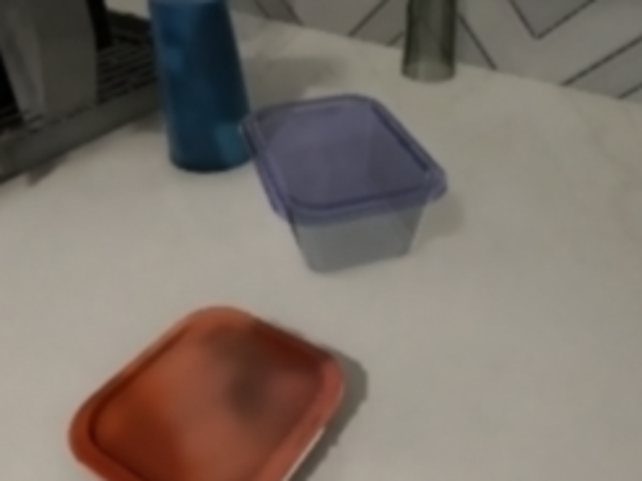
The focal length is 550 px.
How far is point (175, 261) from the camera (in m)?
0.39
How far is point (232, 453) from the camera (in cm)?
24.0
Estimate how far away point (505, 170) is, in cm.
49.1
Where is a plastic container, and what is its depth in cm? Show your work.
Pixel: (328, 248)
Endpoints: (296, 249), (418, 233)
Apparent size = √((418 − 296)² + (249 − 233)²) = 123 px
Physical size ≈ 8.2 cm
Depth = focal length × physical size / apparent size = 550 × 8.2 / 123 = 36.7 cm
